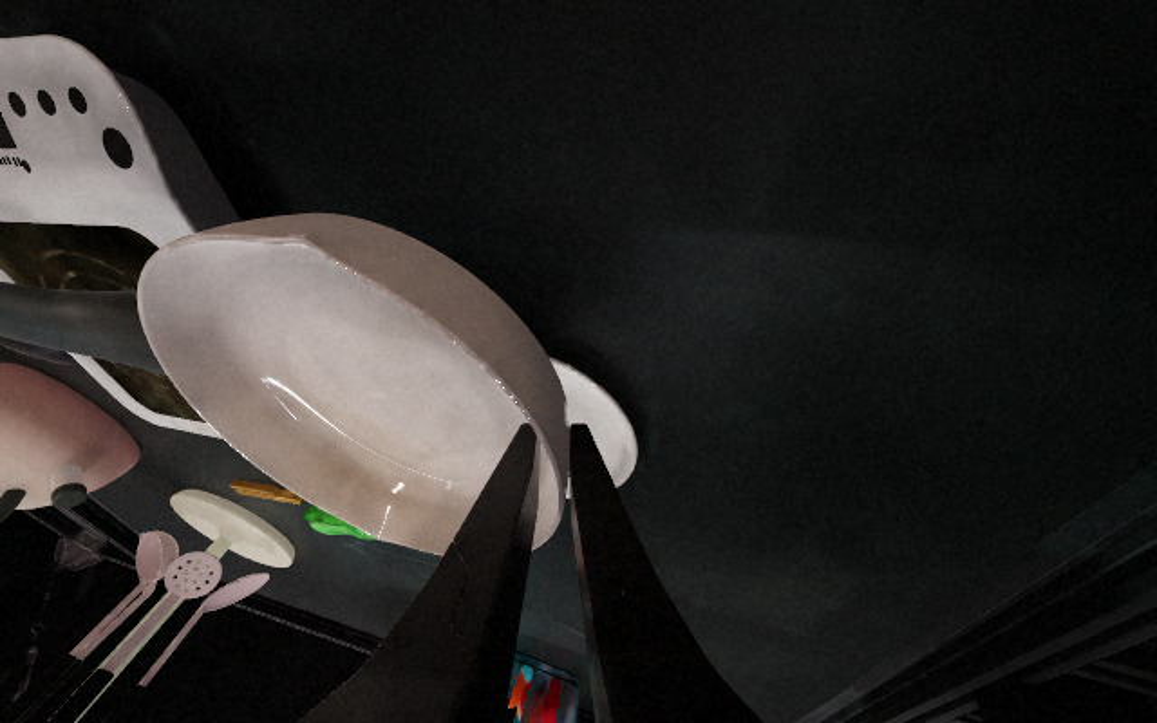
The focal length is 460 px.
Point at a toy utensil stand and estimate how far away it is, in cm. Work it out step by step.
Position in the image: (235, 530)
Endpoints: (169, 502), (292, 563)
Span in the image = √((292 - 169)² + (563 - 502)²) = 137 px
True span ≈ 13.0 cm
Distance from the camera = focal length · true span / span in the image = 460 · 13.0 / 137 = 43.6 cm
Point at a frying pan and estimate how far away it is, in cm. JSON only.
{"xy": [344, 306], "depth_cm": 11.2}
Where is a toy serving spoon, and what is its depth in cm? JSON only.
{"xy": [131, 698], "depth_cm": 35.7}
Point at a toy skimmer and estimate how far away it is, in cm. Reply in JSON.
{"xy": [103, 676], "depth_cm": 34.4}
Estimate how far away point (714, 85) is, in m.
0.112
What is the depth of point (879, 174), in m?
0.115
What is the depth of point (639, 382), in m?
0.183
